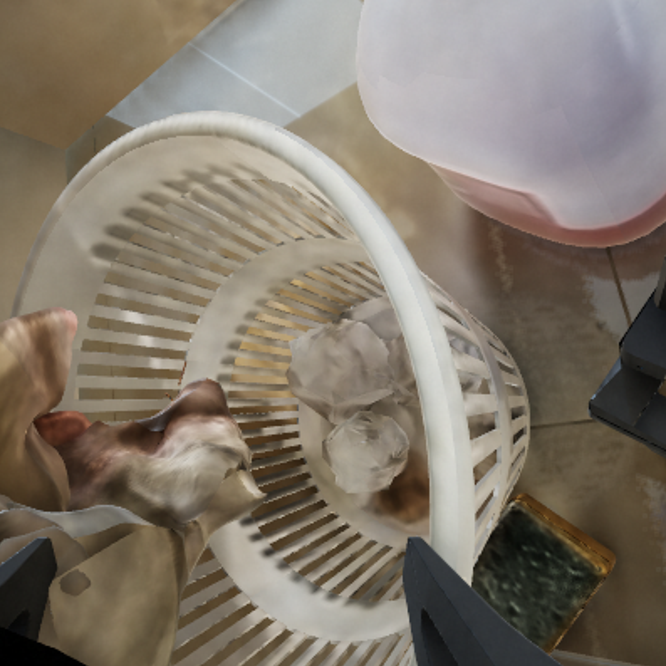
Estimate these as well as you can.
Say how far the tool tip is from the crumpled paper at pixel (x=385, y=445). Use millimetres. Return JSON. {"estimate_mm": 288}
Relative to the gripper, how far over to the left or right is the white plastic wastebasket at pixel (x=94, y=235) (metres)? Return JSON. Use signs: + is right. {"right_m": -0.091}
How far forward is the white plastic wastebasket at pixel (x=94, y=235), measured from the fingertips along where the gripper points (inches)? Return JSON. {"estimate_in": 7.9}
